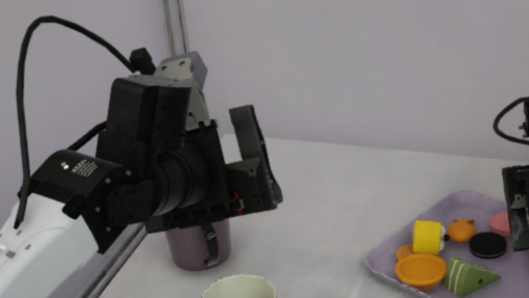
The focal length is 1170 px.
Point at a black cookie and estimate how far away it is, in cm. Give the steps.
Location: (483, 246)
Edges: (469, 245), (506, 245)
Size in pixels = 506 − 469 = 37 px
True size ≈ 4.7 cm
Distance = focal length × true size / size in pixels = 1170 × 4.7 / 37 = 148.6 cm
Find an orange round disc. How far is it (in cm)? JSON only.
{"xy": [425, 270], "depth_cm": 143.5}
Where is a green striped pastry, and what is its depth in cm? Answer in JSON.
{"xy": [458, 271], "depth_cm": 140.8}
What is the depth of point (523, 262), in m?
1.46
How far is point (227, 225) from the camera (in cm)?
153.0
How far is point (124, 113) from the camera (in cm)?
98.6
